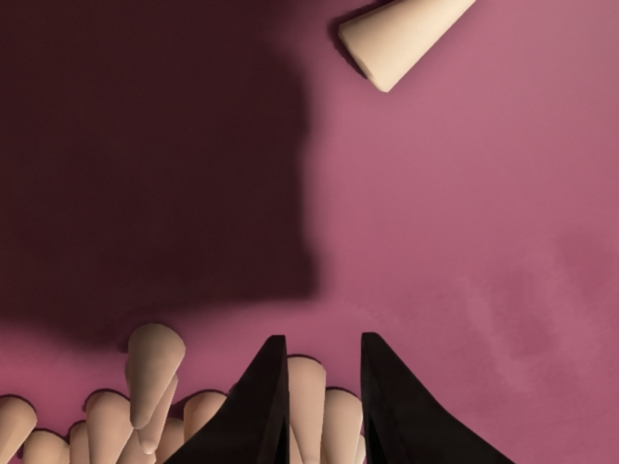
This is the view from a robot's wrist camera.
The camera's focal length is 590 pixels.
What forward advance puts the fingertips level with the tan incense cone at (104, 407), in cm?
Something like 6.0 centimetres.
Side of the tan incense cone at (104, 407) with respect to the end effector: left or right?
It's left for the tan incense cone at (104, 407).
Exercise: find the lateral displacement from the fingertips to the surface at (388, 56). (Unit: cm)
1.5 centimetres to the right to line up with the surface at (388, 56).
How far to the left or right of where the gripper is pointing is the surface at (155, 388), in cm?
4.9 centimetres to the left, more or less.
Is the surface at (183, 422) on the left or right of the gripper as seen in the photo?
Confirmed: left.
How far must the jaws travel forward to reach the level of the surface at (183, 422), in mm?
Approximately 66 millimetres.
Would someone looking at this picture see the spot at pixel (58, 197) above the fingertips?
Yes.
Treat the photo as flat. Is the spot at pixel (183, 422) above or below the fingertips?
The spot at pixel (183, 422) appears below the fingertips in the photo.
